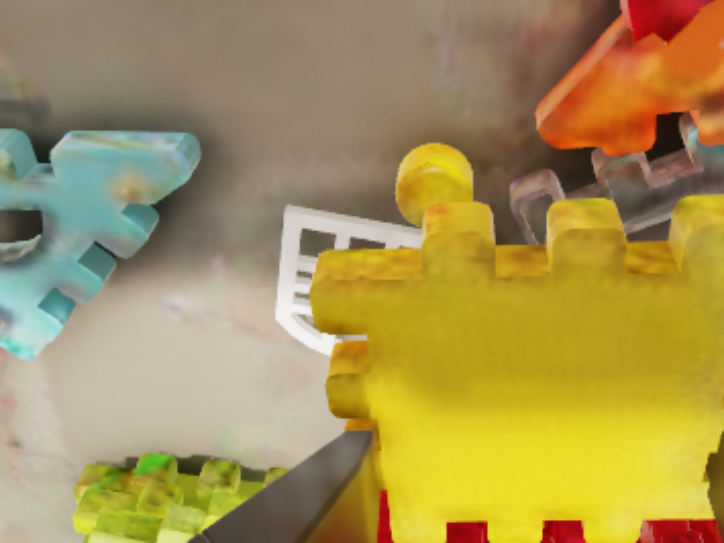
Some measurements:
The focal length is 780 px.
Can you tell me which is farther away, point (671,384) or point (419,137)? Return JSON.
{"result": "point (419,137)"}
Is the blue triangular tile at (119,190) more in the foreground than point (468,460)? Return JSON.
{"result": false}
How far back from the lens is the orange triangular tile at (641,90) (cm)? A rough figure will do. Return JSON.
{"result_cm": 11}
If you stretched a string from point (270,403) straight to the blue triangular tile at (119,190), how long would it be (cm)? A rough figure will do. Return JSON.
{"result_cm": 6}
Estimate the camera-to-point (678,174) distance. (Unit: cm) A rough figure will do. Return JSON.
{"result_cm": 11}
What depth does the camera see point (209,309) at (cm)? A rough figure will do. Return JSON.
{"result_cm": 15}
